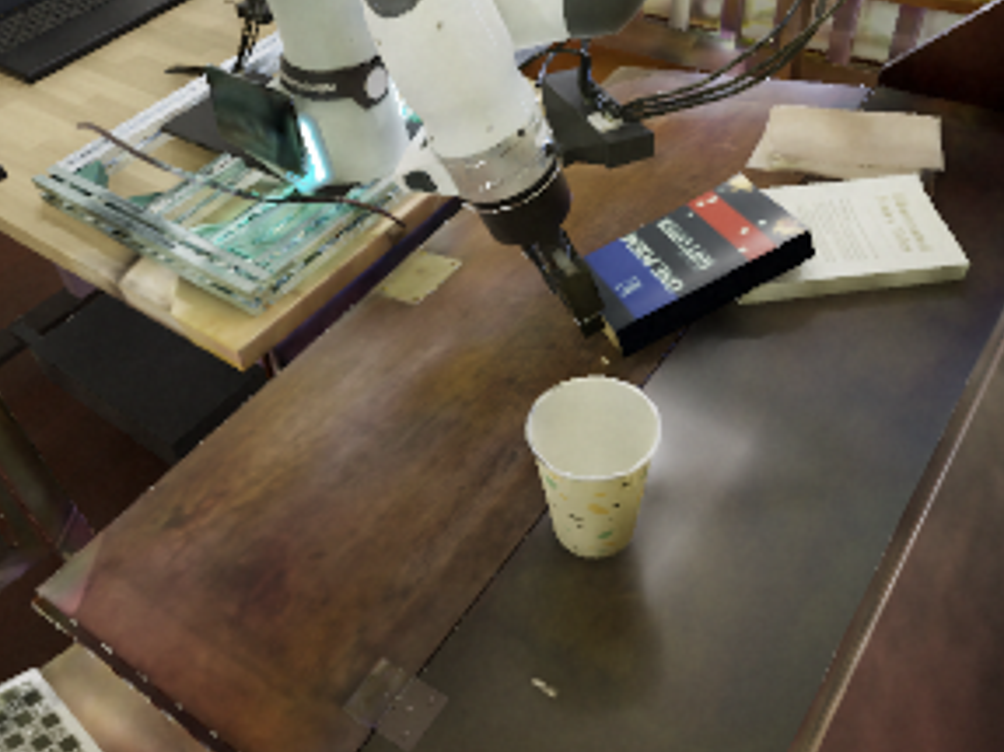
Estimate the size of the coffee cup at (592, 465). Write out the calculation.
Actual size: about 12.7 cm
Endpoints: (592, 377), (592, 556)
Apparent size = 556 - 377 = 179 px
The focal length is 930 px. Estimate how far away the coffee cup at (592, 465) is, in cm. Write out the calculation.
Distance = focal length * actual size / apparent size = 930 * 12.7 / 179 = 66.0 cm
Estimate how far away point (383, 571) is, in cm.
69.3
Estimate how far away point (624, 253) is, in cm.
86.0
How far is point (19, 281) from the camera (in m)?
2.371
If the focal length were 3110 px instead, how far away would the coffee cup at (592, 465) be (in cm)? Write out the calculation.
Distance = focal length * actual size / apparent size = 3110 * 12.7 / 179 = 220.7 cm
